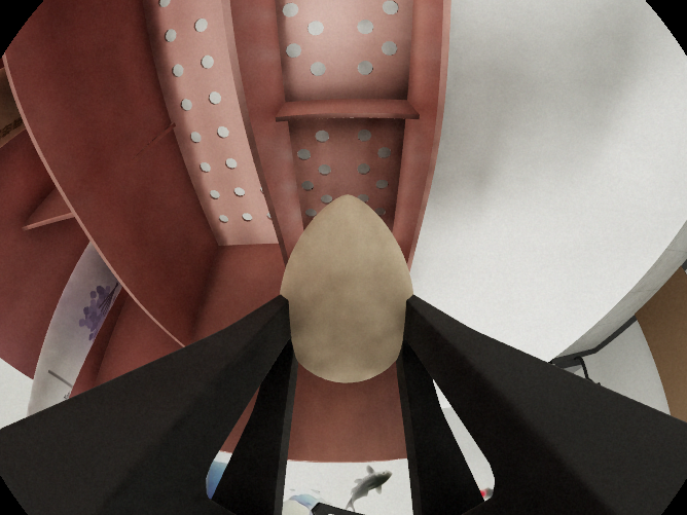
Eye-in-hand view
Relative to the camera, the beige makeup sponge sits at a depth of 6 centimeters.
The beige makeup sponge measures 3 centimeters across.
